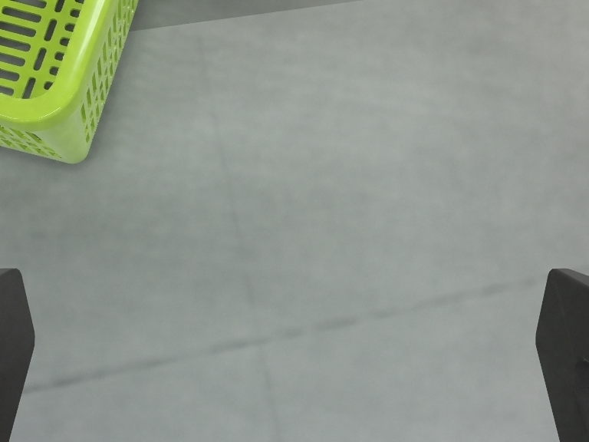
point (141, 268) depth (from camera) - 543 mm.
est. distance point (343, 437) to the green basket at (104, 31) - 335 mm.
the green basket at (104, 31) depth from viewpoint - 401 mm.
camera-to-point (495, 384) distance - 551 mm.
